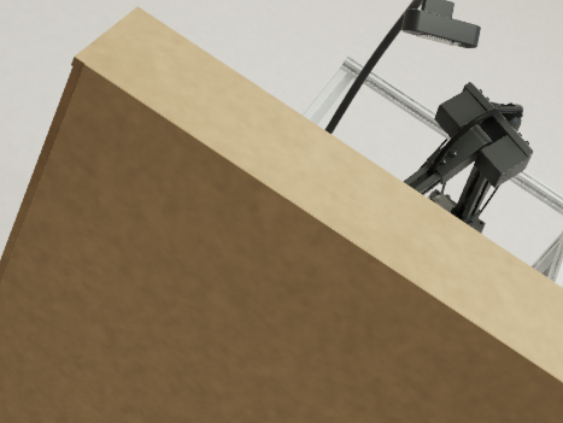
<question>Along the viewing direction, how far away is the point at (349, 184)?</question>
<answer>~937 mm</answer>
<question>Depth reading at the point at (491, 334)?</question>
<answer>~885 mm</answer>
<question>What is the direct line distance between the point at (150, 419) and the point at (491, 334)?</question>
<answer>~404 mm</answer>
<question>Please estimate how far the point at (44, 360) lies from the point at (27, 397).</question>
<answer>~71 mm</answer>
<question>Depth estimate for the point at (27, 397), please.</question>
<answer>~1184 mm</answer>
<question>So is the point at (117, 413) further from the camera than 2000 mm, would you say?</question>
<answer>no</answer>
<question>Please tell me the depth of the point at (150, 419) as seen from the camera.</question>
<answer>~1121 mm</answer>
<question>Camera distance of the point at (289, 375)?</question>
<answer>~1003 mm</answer>
